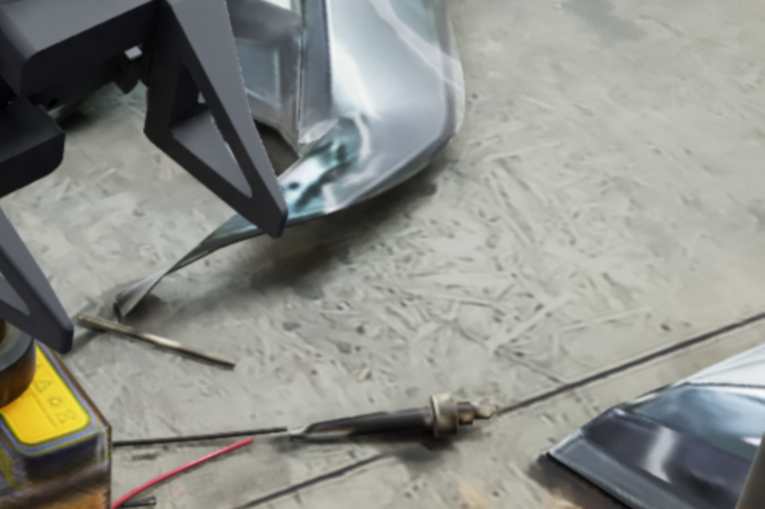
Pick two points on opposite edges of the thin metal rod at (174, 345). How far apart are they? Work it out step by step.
Physical size ≈ 8.4 cm
Opposite edges: (76, 316), (235, 364)
Size in pixels = sqrt((235 - 76)^2 + (364 - 316)^2) = 166 px
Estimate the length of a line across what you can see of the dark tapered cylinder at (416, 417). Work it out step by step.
Physical size ≈ 9.6 cm
Opposite edges: (289, 434), (495, 408)
Size in pixels = sqrt((495 - 289)^2 + (434 - 408)^2) = 208 px
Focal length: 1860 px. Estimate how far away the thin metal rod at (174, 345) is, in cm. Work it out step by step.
Distance from the camera = focal length * physical size / size in pixels = 1860 * 8.4 / 166 = 94.1 cm
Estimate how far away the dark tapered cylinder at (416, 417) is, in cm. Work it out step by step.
Distance from the camera = focal length * physical size / size in pixels = 1860 * 9.6 / 208 = 85.8 cm
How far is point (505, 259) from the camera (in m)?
0.976
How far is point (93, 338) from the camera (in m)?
0.907
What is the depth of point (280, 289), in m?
0.946
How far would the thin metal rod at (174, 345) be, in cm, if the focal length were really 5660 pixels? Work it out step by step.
Distance from the camera = focal length * physical size / size in pixels = 5660 * 8.4 / 166 = 286.4 cm
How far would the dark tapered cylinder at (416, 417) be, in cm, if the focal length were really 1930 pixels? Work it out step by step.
Distance from the camera = focal length * physical size / size in pixels = 1930 * 9.6 / 208 = 89.1 cm
